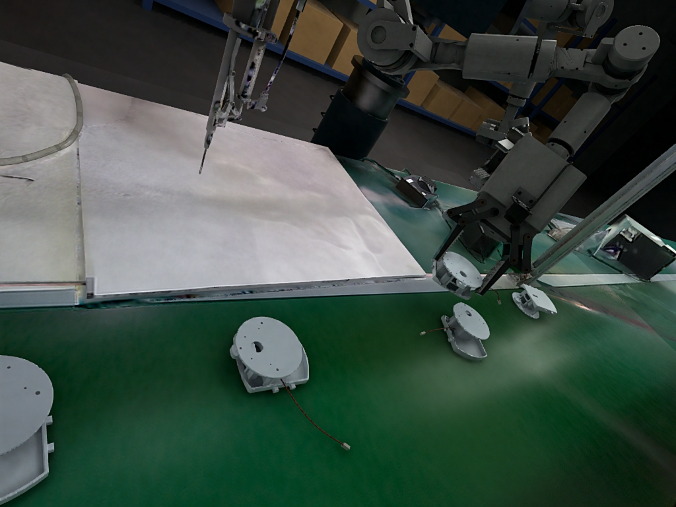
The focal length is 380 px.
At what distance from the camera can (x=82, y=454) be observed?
0.257 metres

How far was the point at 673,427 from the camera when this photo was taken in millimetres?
728

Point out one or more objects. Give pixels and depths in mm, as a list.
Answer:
- white mat (131, 241): 390 mm
- white housing (265, 360): 342 mm
- light grey disc-topped component (455, 267): 524 mm
- translucent hose (59, 145): 429 mm

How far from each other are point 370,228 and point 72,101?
1.535 ft

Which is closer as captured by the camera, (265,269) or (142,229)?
(142,229)

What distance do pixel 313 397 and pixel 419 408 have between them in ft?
0.446

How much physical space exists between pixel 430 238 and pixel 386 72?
1.152 feet

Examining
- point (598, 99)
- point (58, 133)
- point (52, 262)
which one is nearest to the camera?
point (52, 262)

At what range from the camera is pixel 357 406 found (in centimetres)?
39.6

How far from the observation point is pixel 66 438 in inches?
10.17

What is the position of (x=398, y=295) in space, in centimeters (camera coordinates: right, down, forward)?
(9.1, 6.3, 57.8)

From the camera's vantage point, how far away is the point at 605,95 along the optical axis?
513 mm

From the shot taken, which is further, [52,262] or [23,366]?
[52,262]

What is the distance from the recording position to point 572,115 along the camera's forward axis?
0.512 m

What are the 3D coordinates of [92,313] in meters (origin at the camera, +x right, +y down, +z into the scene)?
(-0.208, 0.051, 0.327)

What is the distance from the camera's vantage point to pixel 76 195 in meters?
0.404

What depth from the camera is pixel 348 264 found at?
0.555 m

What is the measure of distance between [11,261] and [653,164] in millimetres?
934
